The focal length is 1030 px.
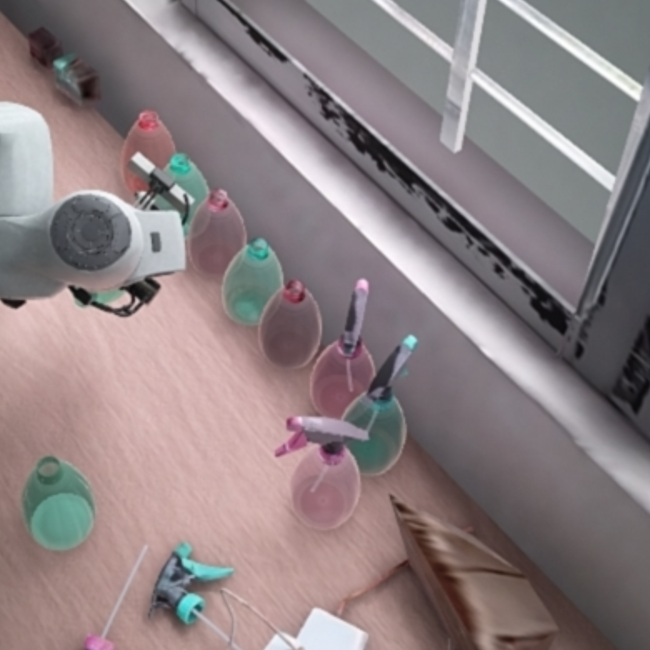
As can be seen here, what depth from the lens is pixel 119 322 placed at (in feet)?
4.585

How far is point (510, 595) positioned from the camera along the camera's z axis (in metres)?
1.141

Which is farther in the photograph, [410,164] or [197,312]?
[197,312]

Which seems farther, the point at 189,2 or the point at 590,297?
the point at 189,2

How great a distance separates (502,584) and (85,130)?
93.7 cm

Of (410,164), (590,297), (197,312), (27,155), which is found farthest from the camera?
(197,312)

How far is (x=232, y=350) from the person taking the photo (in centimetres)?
138.7

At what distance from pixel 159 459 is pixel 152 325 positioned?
0.203 m

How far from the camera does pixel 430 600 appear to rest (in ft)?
3.946

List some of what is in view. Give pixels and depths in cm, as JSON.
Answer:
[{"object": "pink empty bottle", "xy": [207, 257], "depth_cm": 141.1}, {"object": "teal empty bottle", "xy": [49, 515], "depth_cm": 113.3}, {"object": "teal sprayer", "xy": [175, 567], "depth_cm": 118.5}]

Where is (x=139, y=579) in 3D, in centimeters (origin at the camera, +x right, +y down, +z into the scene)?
(-21.4, 29.1, 119.4)

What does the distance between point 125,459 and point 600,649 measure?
599mm

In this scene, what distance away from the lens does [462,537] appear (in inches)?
46.22

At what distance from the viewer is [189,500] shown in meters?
1.256

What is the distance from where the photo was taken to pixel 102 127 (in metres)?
1.610

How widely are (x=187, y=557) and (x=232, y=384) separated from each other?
0.243 m

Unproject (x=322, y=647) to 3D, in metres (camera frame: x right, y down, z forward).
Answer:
(-0.003, 0.350, 1.142)

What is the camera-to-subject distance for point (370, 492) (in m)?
1.284
